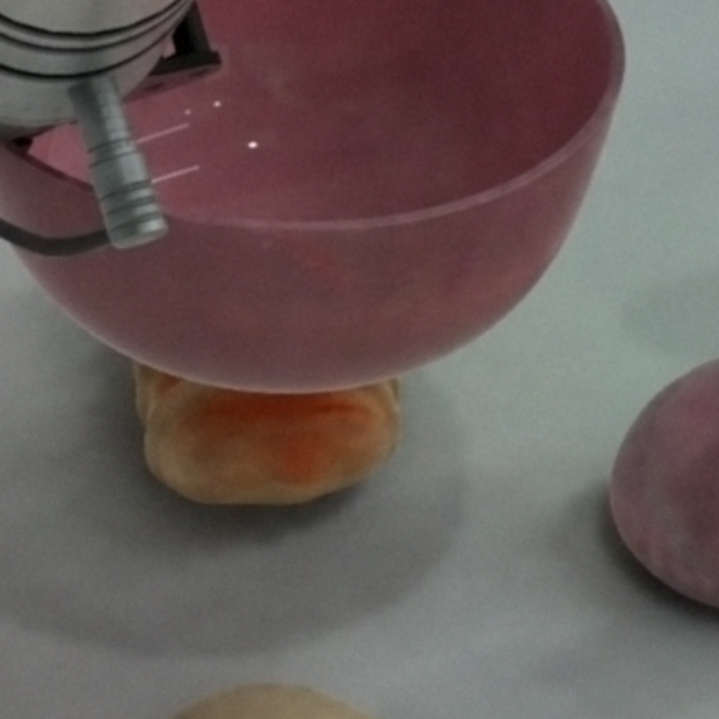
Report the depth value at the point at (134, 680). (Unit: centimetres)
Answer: 111.6
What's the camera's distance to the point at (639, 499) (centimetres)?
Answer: 114.5
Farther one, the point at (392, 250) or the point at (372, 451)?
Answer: point at (372, 451)
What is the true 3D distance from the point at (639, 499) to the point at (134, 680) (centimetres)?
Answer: 12.9
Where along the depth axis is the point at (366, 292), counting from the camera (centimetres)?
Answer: 101.6
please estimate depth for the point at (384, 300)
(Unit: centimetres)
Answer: 102.0
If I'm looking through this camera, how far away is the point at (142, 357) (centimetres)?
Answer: 104.9
